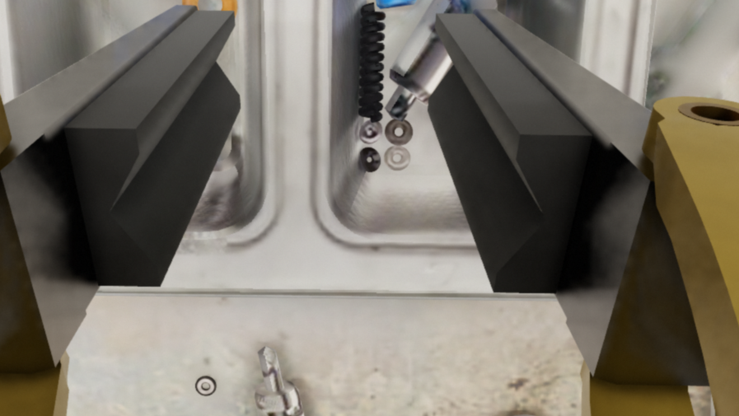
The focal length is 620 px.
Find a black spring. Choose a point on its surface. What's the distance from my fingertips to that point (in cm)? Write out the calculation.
Where the fingertips would meet: pixel (334, 61), depth ≈ 12.8 cm
Black spring: pixel (367, 69), depth ≈ 17.9 cm
Forward = object depth - fingertip depth = 17.9 - 12.8 = 5.1 cm
Right of the fingertips ≈ 0.9 cm
Down from the fingertips ≈ -1.2 cm
Total distance = √(forward² + right² + down²) = √(5.1² + 0.9² + (-1.2)²) = 5.3 cm
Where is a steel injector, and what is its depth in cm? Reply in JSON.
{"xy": [272, 395], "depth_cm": 20.0}
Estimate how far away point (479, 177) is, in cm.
8.9
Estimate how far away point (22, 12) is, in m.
0.15
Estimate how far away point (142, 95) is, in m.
0.07
